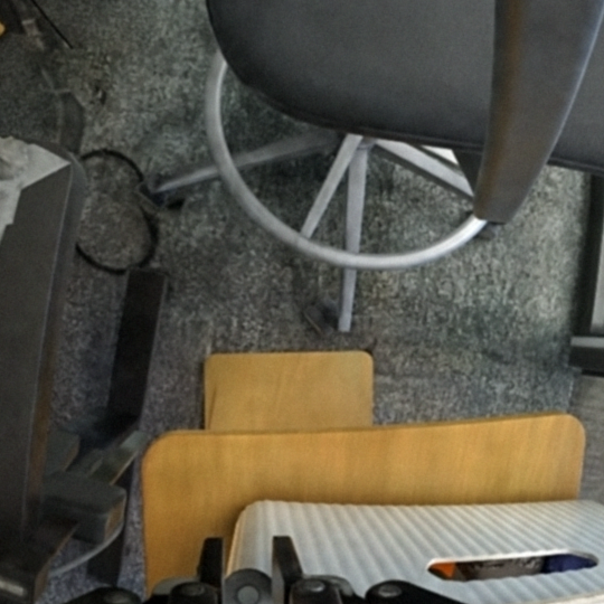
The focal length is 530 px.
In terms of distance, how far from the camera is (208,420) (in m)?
0.961

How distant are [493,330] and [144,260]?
2.372 ft

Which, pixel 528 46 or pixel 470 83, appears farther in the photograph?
pixel 470 83

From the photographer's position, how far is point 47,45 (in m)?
0.974

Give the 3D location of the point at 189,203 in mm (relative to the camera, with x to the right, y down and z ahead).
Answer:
(-216, -193, 996)

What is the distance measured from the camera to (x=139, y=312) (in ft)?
2.900

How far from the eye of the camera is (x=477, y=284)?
1.059 meters

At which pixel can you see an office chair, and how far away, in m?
(517, 38), 0.103 m

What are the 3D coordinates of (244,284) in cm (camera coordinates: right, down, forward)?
(-11.0, -3.3, 100.1)

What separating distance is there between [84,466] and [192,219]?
71.5 centimetres

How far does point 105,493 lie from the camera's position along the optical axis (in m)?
0.291

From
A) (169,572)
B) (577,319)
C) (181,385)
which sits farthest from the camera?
(577,319)

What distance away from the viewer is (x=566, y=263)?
109.1cm

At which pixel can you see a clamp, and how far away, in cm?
(72, 503), 26.2 cm

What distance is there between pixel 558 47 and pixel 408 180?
0.980 meters

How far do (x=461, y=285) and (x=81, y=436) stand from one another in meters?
0.775

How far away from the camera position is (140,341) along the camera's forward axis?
882 millimetres

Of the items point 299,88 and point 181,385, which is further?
point 181,385

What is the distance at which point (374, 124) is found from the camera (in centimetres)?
27.6
